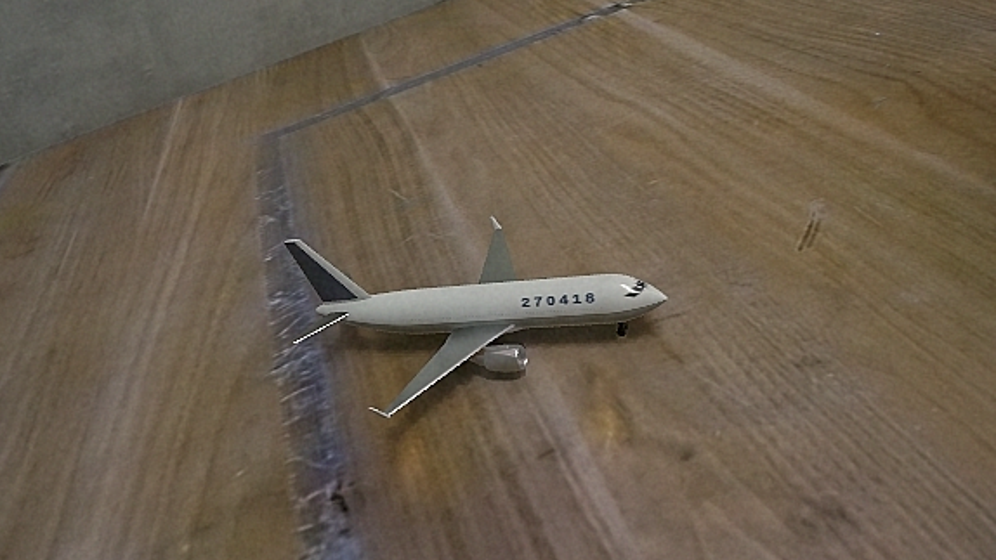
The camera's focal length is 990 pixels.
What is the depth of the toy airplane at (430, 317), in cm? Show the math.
True span ~ 13.8 cm
Edges: (300, 332), (660, 292)
Apparent span = sqrt((660 - 300)**2 + (332 - 292)**2) = 362 px
Distance = focal length * true span / apparent span = 990 * 13.8 / 362 = 37.7 cm
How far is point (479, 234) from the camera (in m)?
0.46
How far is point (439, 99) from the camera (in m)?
0.66
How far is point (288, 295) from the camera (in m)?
0.47
